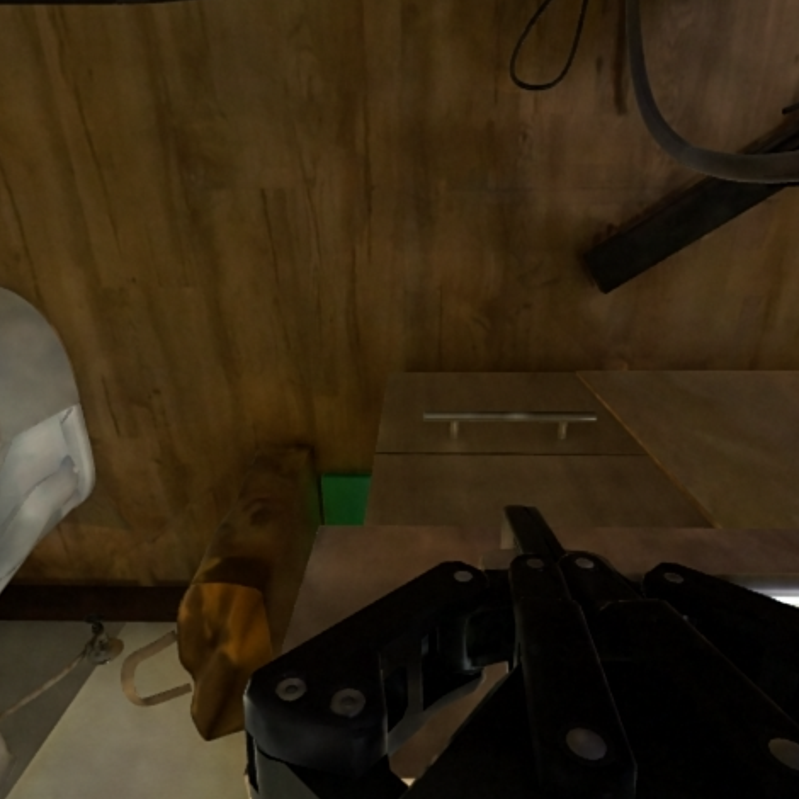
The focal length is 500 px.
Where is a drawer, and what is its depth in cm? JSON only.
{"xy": [507, 415], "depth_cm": 57.5}
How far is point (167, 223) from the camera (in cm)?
82.2
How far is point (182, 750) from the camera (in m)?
0.804
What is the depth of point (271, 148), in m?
0.774
